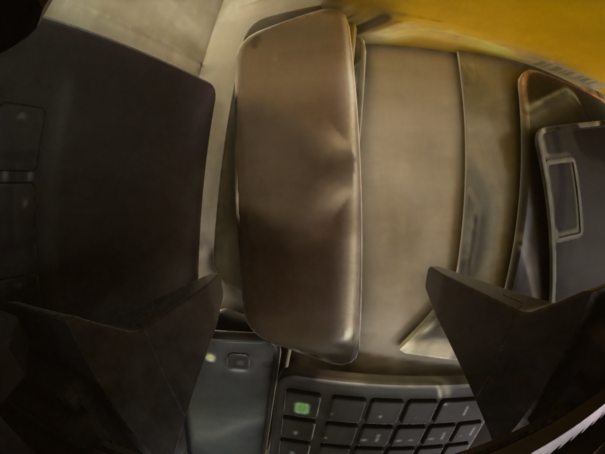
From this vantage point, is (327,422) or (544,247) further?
(327,422)

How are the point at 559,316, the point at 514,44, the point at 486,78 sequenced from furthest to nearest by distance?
1. the point at 486,78
2. the point at 514,44
3. the point at 559,316

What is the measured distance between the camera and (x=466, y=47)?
0.101m

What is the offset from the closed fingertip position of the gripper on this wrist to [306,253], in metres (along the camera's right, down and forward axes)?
(-0.008, -0.013, -0.003)

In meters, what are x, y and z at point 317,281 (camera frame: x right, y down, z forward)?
(0.006, 0.021, 0.106)

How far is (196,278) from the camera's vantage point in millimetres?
138

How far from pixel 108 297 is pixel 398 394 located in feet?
0.440

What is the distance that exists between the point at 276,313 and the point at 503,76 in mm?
161

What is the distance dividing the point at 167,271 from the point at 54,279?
0.187ft

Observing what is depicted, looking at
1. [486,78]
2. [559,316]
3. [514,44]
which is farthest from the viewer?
[486,78]

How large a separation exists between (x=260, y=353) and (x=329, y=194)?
8.5cm

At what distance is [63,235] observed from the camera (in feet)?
0.208

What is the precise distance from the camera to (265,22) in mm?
112

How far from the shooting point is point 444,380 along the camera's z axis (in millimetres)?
112

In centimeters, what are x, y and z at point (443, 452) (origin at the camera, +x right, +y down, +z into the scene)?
(8.4, 13.4, 11.0)

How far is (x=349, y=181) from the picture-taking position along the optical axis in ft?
0.322

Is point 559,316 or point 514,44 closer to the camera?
point 559,316

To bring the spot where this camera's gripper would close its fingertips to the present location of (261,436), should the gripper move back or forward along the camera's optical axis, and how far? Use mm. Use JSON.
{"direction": "forward", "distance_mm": 30}

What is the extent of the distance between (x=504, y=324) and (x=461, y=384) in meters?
0.075

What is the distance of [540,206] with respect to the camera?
0.091 metres

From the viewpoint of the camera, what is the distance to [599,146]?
0.068 m

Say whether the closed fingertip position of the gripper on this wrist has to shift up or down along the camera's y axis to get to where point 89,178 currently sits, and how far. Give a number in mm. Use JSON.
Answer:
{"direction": "up", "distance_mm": 39}

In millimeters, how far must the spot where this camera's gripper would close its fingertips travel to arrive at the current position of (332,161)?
48

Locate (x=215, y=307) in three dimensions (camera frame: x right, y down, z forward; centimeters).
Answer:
(-3.3, 3.0, 9.8)

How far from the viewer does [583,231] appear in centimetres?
7.7

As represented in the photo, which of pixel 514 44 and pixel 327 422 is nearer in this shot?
pixel 514 44

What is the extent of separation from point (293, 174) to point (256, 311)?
0.198ft
